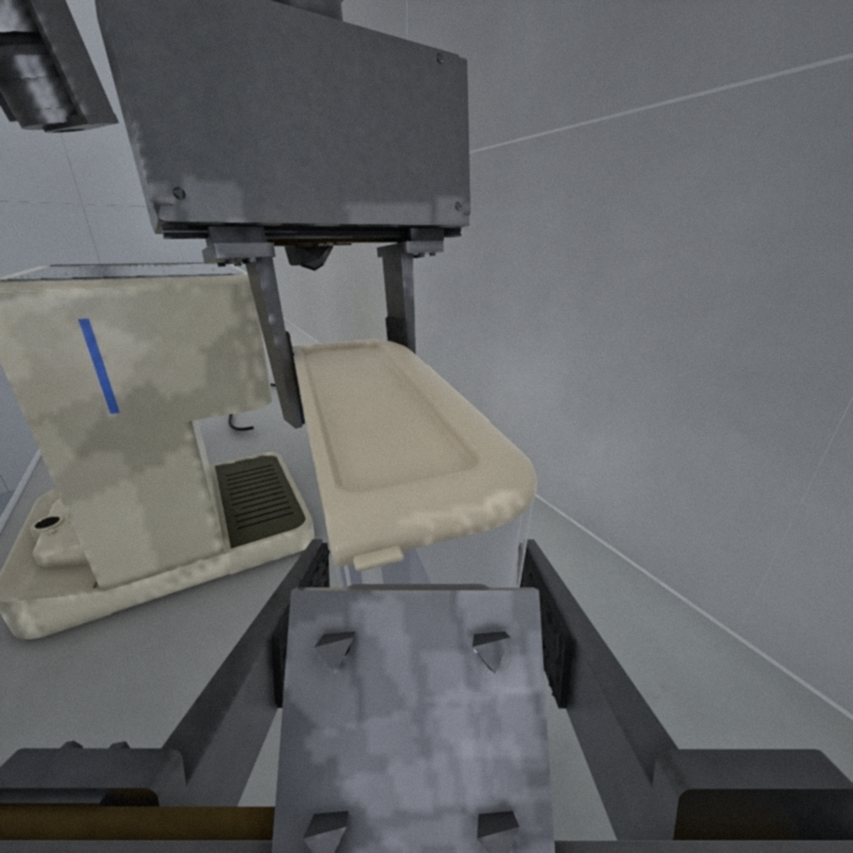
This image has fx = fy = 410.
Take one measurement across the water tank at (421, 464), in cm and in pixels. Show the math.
Physical span ≈ 6.7 cm
Edge pixels: (316, 474), (526, 455)
Apparent span = √((526 − 316)² + (474 − 455)²) = 211 px
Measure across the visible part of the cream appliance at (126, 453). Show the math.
Physical span ≈ 29.3 cm
Edge pixels: (76, 264), (164, 595)
Apparent span = √((164 − 76)² + (595 − 264)²) = 342 px
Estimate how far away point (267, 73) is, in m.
0.173
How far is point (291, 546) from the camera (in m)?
0.436
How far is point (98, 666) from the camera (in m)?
0.325
